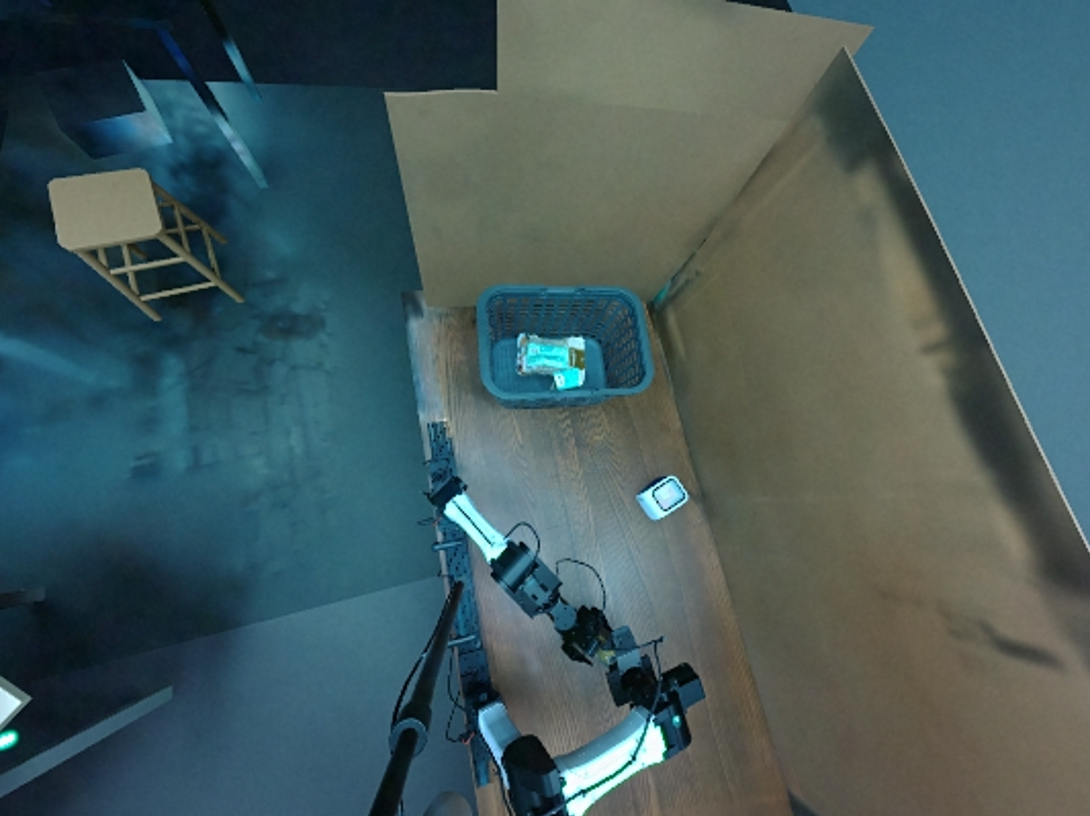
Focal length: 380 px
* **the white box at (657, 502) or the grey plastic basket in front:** The grey plastic basket
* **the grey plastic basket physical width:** 43.9 cm
